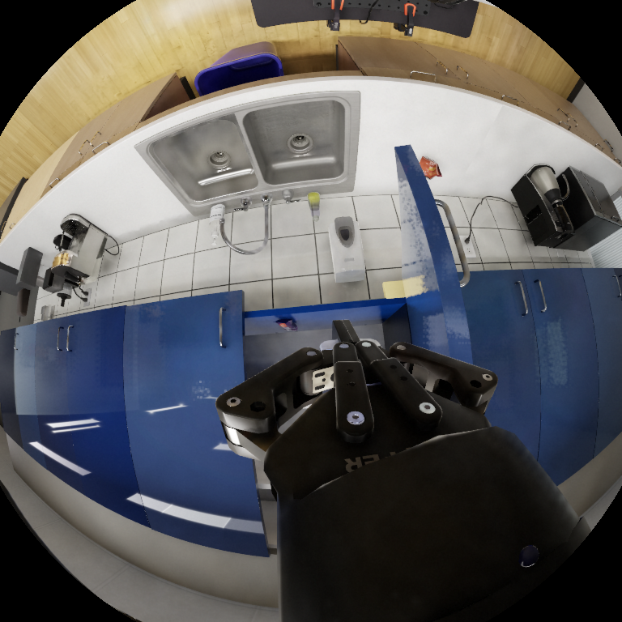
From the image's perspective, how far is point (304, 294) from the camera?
102.4cm

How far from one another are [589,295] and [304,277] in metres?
1.284

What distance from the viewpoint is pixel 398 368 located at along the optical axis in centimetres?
9.6

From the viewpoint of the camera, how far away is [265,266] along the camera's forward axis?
1.069m

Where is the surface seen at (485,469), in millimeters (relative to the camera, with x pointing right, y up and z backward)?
(30, -27, -28)

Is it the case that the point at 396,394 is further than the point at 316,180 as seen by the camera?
No

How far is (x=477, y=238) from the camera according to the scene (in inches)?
39.86

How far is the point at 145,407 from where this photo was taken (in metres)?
0.604

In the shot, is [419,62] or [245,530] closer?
[245,530]

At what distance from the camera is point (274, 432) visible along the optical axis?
0.080m

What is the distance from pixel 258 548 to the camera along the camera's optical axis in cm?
48.1

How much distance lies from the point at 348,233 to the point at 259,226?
1.457 feet

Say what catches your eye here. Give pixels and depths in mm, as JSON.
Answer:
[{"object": "cupboard door", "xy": [55, 380], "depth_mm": 657}, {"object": "blue cabinet door", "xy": [562, 371], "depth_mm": 505}]

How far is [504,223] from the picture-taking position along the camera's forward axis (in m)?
1.019

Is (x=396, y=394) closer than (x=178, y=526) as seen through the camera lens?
Yes

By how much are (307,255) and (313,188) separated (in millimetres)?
324

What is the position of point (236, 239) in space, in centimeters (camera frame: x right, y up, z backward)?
(-35.7, 34.5, -111.5)

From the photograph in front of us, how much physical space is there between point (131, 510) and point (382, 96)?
1698mm
